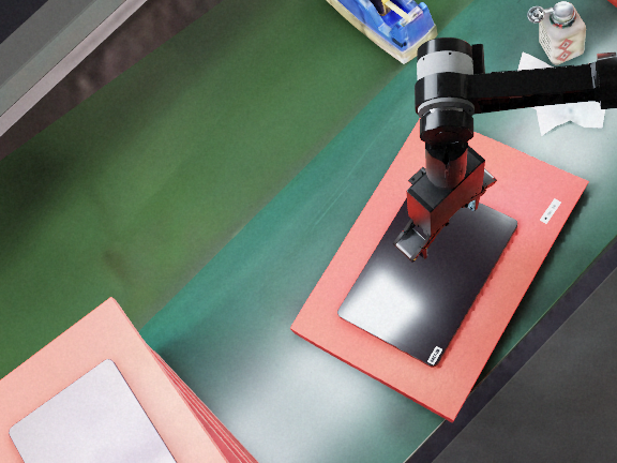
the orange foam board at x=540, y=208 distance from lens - 5 feet
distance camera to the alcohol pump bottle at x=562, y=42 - 6 feet
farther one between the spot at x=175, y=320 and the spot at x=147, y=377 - the spot at x=175, y=320
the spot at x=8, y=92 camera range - 3 feet
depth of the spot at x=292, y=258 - 6 feet
